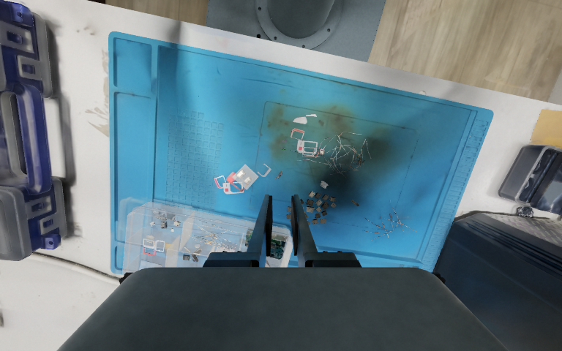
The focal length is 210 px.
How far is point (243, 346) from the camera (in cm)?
6.3
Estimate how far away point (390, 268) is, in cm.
9.6
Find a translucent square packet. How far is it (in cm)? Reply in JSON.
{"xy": [246, 173], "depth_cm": 25.6}
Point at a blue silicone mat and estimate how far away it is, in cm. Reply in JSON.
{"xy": [175, 129], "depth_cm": 24.8}
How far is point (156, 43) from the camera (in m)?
0.22
